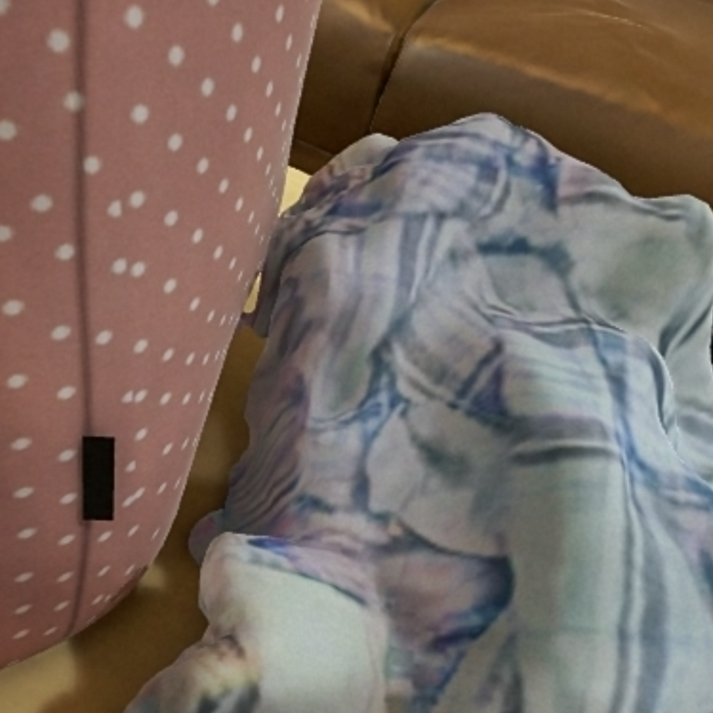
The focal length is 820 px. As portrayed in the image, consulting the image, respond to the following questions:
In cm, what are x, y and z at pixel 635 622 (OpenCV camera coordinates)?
(7.8, 7.6, 24.1)

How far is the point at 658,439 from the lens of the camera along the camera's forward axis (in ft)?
0.918

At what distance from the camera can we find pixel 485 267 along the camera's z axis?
1.011 ft

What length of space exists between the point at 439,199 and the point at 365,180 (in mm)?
30

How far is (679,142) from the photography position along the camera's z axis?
82.0 cm

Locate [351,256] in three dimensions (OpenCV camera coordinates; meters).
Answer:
(-0.003, -0.033, 0.296)

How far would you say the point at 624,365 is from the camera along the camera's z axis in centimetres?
28.3

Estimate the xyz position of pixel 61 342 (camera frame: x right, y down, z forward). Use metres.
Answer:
(-0.074, -0.004, 0.201)

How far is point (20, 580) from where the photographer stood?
241 millimetres

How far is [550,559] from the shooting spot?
0.819 feet

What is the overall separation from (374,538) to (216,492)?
114 millimetres

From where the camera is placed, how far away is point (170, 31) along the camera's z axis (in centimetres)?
18.9

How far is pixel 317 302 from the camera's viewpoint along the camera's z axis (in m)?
0.295

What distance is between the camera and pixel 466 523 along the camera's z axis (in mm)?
273
